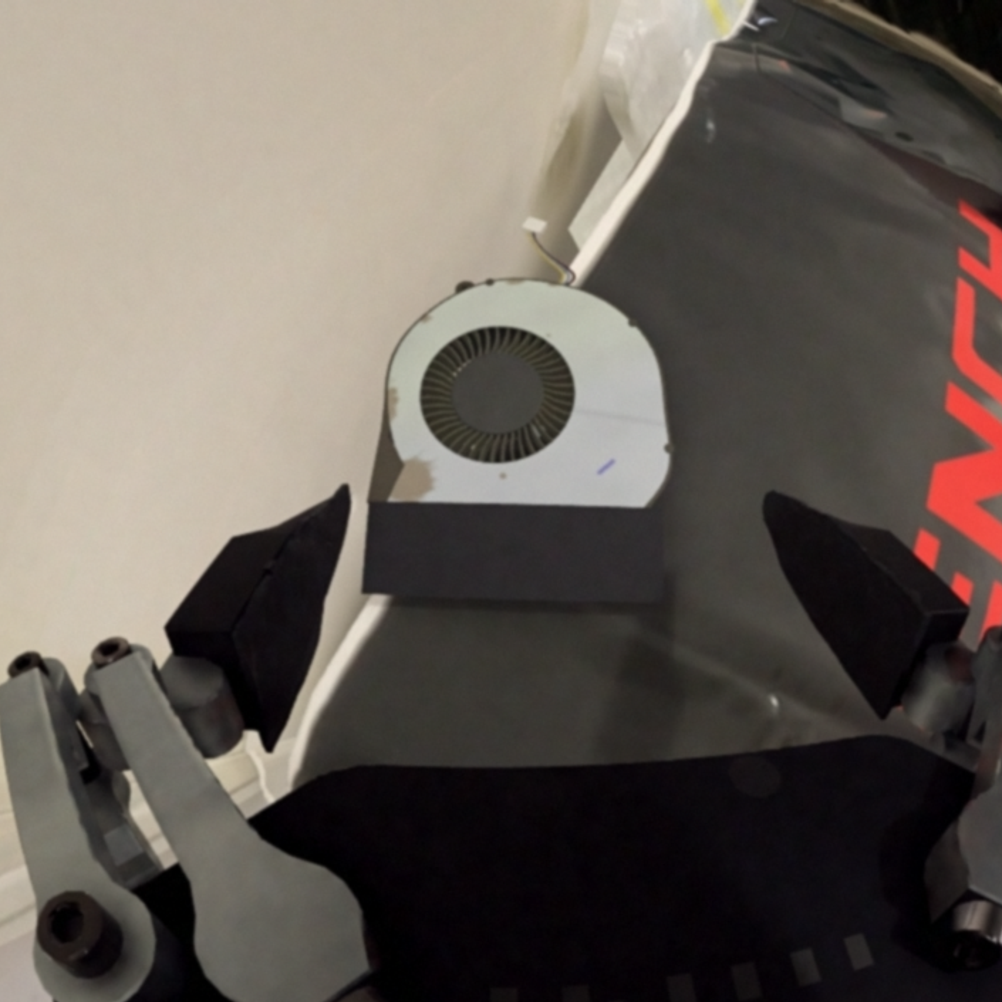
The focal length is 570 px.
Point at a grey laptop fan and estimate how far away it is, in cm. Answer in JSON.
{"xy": [583, 488], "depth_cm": 15.3}
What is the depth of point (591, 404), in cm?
15.7
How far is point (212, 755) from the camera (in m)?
0.065
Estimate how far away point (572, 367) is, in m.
0.160
